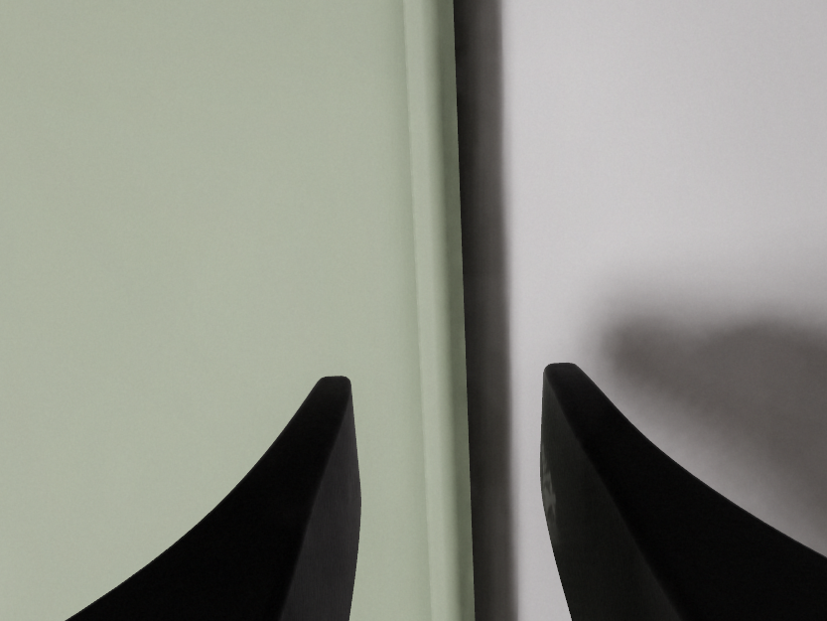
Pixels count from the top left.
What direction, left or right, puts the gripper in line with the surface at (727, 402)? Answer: Right.
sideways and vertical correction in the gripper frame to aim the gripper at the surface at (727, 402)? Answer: 5.3 centimetres right and 1.1 centimetres down.
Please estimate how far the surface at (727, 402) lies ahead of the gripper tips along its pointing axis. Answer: 2.3 centimetres.
